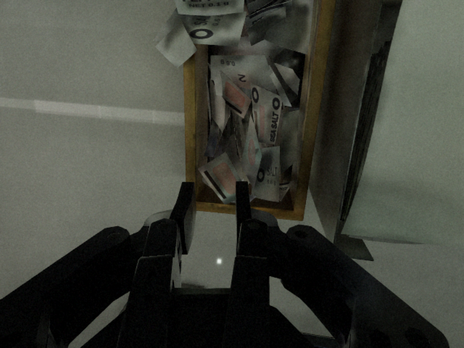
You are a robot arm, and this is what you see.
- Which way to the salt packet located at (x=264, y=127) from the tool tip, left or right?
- right
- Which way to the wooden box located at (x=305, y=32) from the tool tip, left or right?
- right
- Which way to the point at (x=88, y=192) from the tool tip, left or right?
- left
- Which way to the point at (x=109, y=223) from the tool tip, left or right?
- left
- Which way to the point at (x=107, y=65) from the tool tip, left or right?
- left
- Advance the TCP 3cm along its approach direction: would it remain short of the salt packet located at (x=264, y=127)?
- yes
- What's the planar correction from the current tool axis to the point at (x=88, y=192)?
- 14.2cm to the left, 6.6cm down
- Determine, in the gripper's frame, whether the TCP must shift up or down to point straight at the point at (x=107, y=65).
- up
